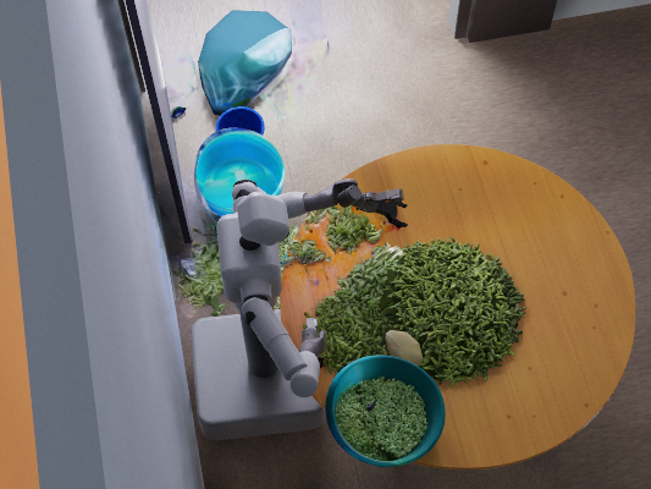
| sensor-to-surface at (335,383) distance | 422 cm |
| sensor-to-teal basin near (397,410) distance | 426 cm |
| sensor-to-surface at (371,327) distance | 440 cm |
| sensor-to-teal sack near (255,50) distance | 579 cm |
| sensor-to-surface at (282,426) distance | 494 cm |
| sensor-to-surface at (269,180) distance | 561 cm |
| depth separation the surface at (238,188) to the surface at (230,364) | 80 cm |
